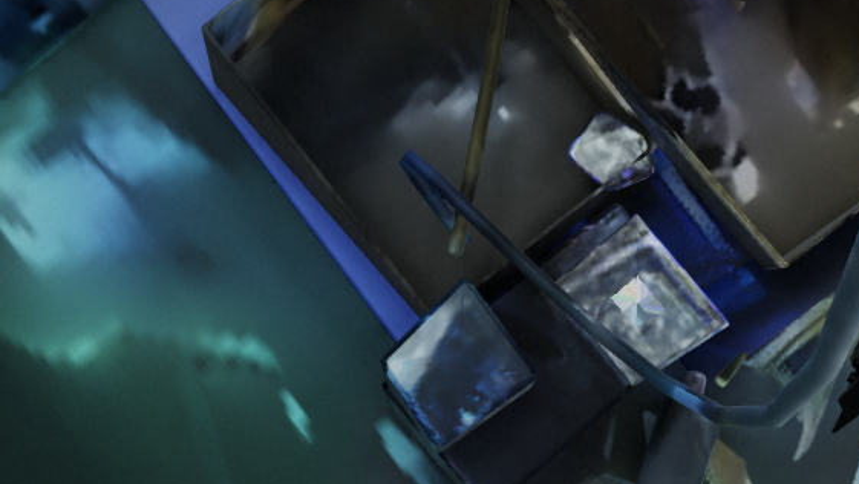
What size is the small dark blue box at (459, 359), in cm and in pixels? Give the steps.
Physical size ≈ 6.6 cm
Edge pixels: (401, 403), (503, 327)
Apparent size = √((503 − 401)² + (403 − 327)²) = 127 px
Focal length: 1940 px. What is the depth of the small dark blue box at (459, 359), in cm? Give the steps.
Depth = focal length × physical size / apparent size = 1940 × 6.6 / 127 = 100.8 cm
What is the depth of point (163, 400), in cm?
114.2
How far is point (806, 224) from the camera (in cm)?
117.3
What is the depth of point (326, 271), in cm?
116.2
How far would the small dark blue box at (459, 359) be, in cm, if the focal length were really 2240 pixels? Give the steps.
Depth = focal length × physical size / apparent size = 2240 × 6.6 / 127 = 116.4 cm
